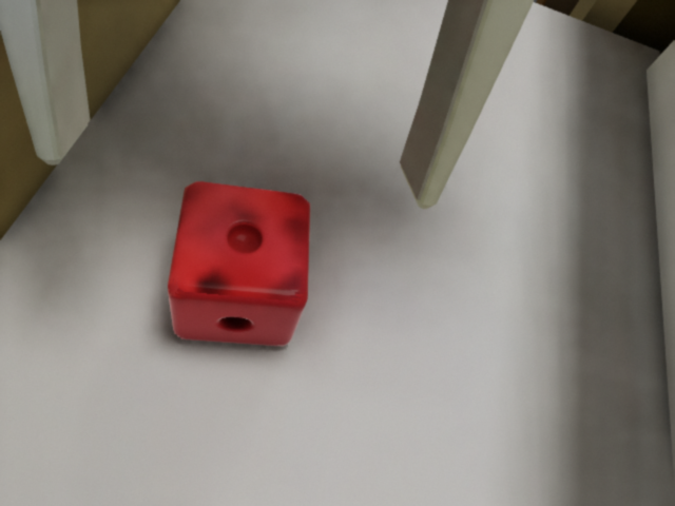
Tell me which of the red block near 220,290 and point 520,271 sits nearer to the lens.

red block near 220,290

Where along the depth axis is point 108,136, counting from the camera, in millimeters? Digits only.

185

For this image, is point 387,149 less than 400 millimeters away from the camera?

Yes.

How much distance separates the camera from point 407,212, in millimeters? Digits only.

198

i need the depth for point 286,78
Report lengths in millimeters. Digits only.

218

